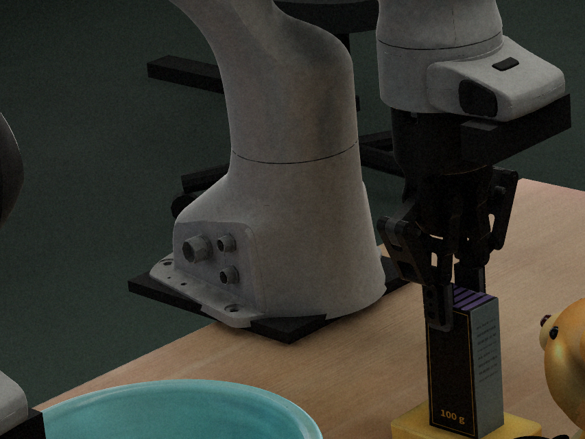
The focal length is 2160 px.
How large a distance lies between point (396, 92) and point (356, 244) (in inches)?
15.37

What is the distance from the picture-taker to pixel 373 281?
1.880 meters

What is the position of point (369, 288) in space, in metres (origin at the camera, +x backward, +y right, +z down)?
(-1.875, 0.067, 0.060)

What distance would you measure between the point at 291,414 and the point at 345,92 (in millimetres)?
396

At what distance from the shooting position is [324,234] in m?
1.839

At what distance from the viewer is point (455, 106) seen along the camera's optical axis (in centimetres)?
146.5

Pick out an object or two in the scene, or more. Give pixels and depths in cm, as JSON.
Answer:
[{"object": "small box", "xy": [457, 376], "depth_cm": 157.5}]

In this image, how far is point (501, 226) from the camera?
1.579m

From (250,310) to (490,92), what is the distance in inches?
18.90

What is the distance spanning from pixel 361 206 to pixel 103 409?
0.393 metres

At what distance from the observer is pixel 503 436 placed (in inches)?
62.35

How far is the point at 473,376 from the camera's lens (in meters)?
1.563

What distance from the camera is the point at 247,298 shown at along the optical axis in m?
1.872

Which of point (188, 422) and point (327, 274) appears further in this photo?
point (327, 274)

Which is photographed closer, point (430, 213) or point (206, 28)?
point (430, 213)

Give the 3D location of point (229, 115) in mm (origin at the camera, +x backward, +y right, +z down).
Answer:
(-1841, -54, -89)

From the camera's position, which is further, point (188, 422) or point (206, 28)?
point (206, 28)

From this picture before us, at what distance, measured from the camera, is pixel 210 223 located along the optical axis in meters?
1.886
